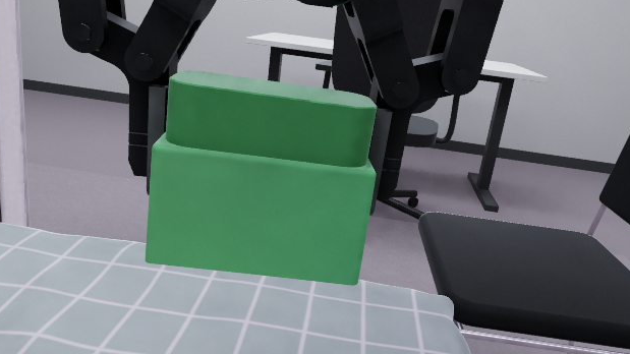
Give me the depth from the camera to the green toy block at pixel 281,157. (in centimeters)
15.0 centimeters
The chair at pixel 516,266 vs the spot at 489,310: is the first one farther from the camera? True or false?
True
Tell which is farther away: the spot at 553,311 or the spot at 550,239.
The spot at 550,239
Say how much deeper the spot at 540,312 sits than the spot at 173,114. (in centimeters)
76.7 centimeters
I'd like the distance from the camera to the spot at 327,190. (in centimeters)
15.2 centimeters
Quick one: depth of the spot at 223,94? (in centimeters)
14.4 centimeters
